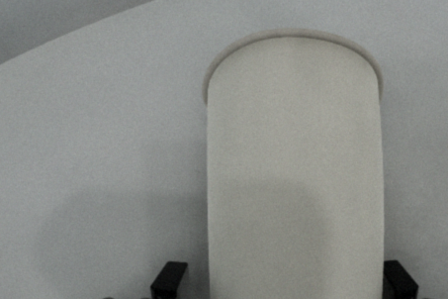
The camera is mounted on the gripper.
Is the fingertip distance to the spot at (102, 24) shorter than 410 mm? Yes.
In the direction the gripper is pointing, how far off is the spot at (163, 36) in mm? 108
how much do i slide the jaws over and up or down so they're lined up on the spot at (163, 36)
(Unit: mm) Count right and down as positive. (-67, -100)
